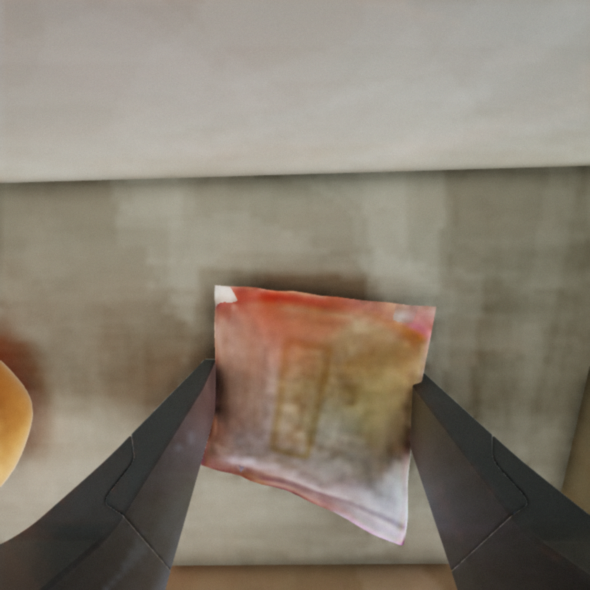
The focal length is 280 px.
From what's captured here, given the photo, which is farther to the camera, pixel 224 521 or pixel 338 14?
pixel 224 521

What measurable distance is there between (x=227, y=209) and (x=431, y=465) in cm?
10.4

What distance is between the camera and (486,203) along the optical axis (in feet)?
0.32

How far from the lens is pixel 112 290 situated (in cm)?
10.8

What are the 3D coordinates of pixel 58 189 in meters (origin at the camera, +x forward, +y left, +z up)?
(0.100, 0.085, 0.038)

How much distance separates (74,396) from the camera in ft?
0.39

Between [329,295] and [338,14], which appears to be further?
[329,295]

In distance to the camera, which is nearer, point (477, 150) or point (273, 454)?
point (477, 150)

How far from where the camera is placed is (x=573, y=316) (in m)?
0.11

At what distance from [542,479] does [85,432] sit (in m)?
0.16

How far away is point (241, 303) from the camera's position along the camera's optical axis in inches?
3.62

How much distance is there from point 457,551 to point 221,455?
0.243 ft

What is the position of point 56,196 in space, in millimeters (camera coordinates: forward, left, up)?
(100, 86, 36)

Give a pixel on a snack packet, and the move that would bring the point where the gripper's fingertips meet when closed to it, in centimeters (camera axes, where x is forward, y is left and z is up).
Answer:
(274,353), offset (-1.6, 1.0, 0.9)

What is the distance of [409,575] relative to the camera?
13.1cm

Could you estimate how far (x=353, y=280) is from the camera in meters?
0.11

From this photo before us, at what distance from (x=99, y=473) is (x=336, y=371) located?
0.207 ft

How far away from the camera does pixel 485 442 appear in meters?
0.07
